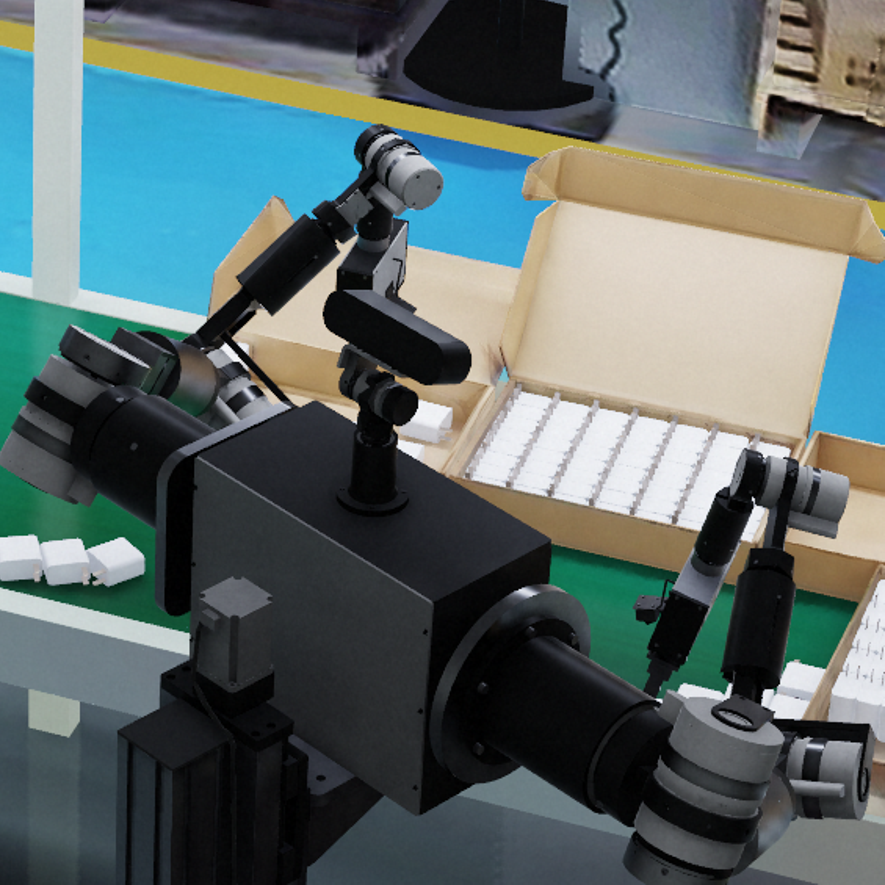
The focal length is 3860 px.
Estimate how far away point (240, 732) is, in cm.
364.6
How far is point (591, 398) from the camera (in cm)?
475.7
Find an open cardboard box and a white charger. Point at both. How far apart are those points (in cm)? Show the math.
Open cardboard box: pixel (732, 351), depth ≈ 475.2 cm
White charger: pixel (25, 552), depth ≈ 446.7 cm
Offset across the image ≈ 87.6 cm
Depth offset = 475.2 - 446.7 = 28.5 cm
Straight-line distance = √(offset across the image² + depth offset²) = √(87.6² + 28.5²) = 92.1 cm
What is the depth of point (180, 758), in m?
3.619
